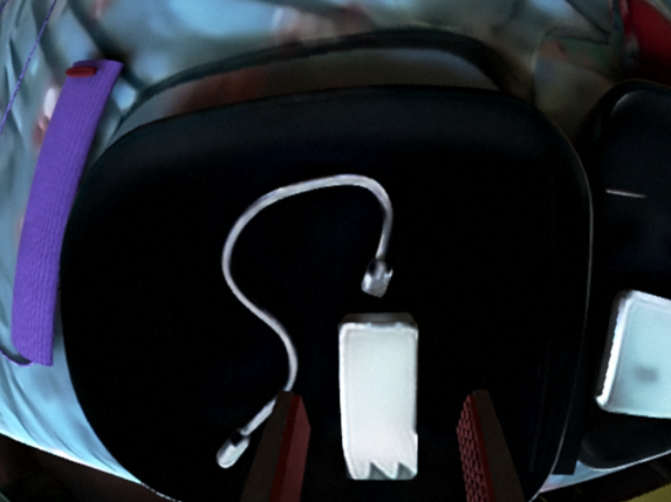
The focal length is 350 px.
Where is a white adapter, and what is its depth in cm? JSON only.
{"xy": [384, 437], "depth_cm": 13.5}
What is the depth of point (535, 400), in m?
0.132
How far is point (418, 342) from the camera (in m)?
0.153
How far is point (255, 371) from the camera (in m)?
0.159
